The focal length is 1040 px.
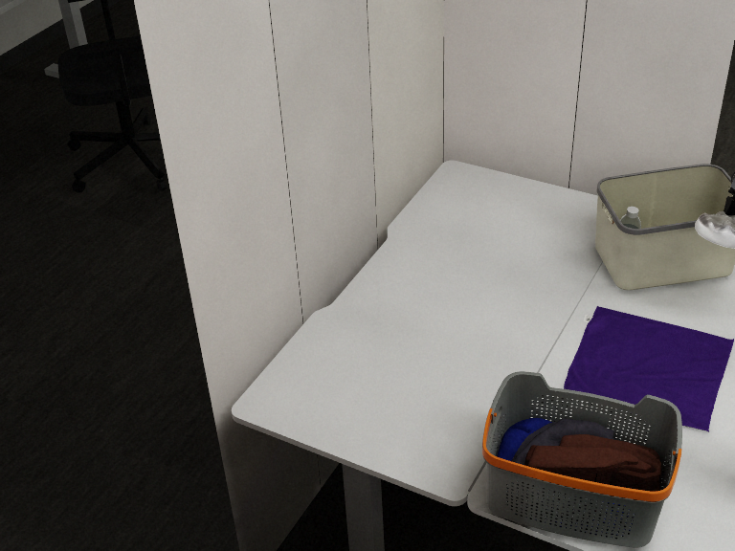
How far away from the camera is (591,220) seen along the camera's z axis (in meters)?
2.934

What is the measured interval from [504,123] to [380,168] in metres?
0.447

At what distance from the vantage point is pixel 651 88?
2841 millimetres

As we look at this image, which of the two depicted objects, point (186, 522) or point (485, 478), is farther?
point (186, 522)

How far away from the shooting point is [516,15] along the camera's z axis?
2854 mm

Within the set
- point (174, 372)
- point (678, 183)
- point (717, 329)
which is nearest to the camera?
point (717, 329)

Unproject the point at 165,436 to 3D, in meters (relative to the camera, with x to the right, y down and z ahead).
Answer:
(-0.657, 0.523, 3.364)

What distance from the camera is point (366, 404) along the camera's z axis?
2408mm

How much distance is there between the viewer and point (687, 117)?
2.855 m

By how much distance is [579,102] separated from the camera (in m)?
2.943

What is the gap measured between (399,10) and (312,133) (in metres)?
0.468

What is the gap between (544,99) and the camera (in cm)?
297.7

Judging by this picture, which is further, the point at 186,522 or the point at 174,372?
the point at 174,372

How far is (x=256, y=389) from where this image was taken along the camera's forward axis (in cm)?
246.0

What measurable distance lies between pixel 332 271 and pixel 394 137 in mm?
426

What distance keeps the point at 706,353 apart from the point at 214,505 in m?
1.518

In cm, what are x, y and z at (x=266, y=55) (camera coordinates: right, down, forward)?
(-21.5, -46.8, 220.7)
